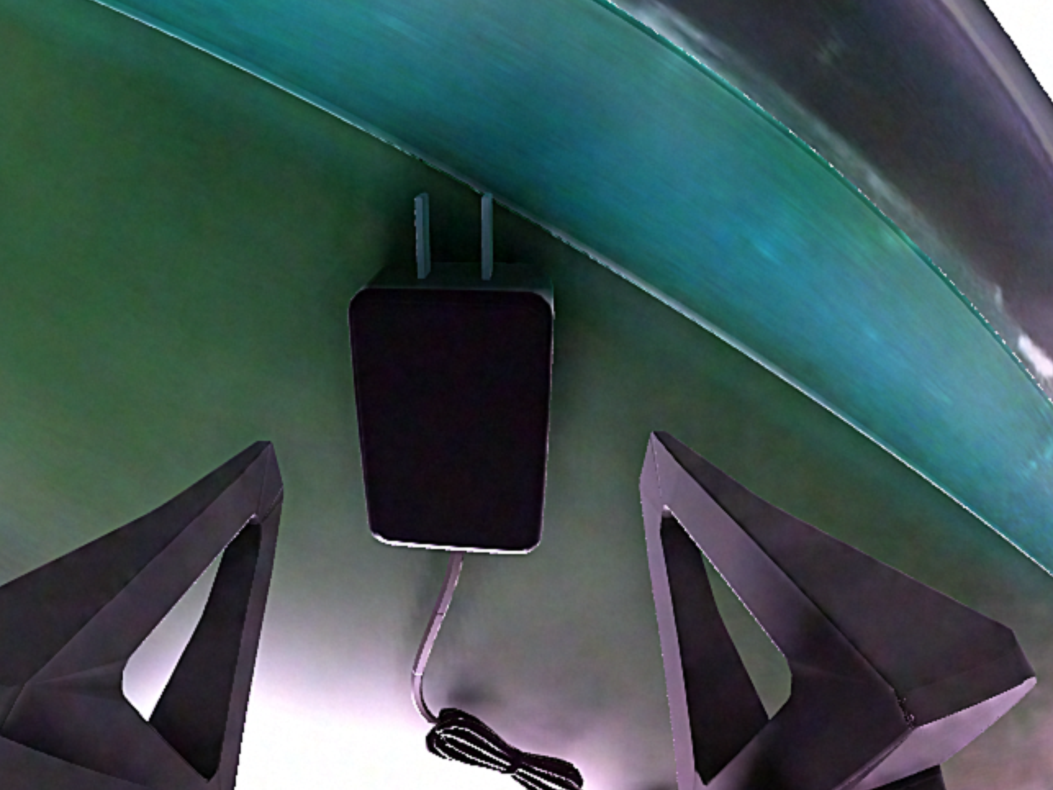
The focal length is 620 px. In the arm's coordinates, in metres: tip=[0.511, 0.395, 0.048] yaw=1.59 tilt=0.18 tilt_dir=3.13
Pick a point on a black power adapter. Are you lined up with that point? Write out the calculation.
Black power adapter: pixel (449, 444)
Where the gripper would land: (460, 447)
Offset right in the picture ~ -0.002 m
Offset up in the picture ~ 0.000 m
Picture right, in the arm's axes = (cos(yaw), sin(yaw)) = (cos(1.59), sin(1.59)) = (-0.019, 1.000)
Picture up, in the arm's axes = (-sin(yaw), cos(yaw)) = (-1.000, -0.019)
Move = offset right * picture right + offset up * picture up = -0.002 * (-0.019, 1.000) + 0.000 * (-1.000, -0.019) = (0.000, -0.002) m
Goal = tip + move = (0.511, 0.395) + (0.000, -0.002) = (0.511, 0.393) m
Distance to move = sqrt(0.000**2 + (-0.002)**2) = 0.002 m
Lined up (within 0.02 m)? 0.002 < 0.02, so yes
